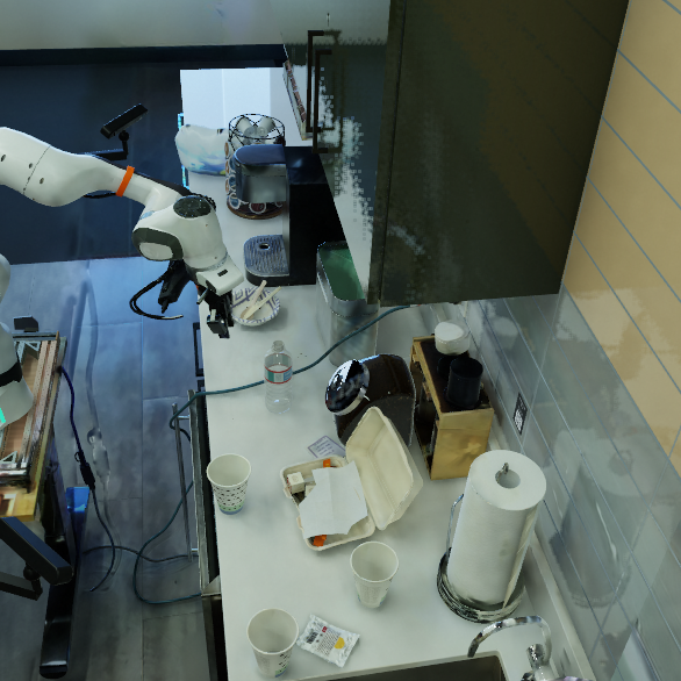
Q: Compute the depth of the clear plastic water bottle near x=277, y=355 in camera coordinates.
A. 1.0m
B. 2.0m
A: B
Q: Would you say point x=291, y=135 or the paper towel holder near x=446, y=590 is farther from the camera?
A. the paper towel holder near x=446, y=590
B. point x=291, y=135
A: B
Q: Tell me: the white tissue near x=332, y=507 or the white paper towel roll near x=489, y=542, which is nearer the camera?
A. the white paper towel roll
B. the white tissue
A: A
